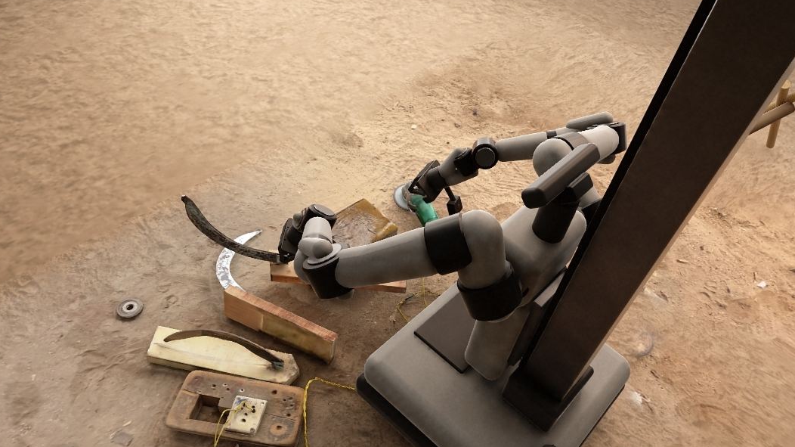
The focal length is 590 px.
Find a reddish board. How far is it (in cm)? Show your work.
Location: (245, 307)
Opposite edges: (216, 272), (330, 364)
Span in pixels = √((330 - 216)² + (364 - 272)²) = 146 px
Actual span ≈ 39.7 cm
Depth = focal length · actual span / span in pixels = 590 · 39.7 / 146 = 160.4 cm
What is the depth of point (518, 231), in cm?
101.6
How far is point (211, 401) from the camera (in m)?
1.362
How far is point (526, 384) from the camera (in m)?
1.226
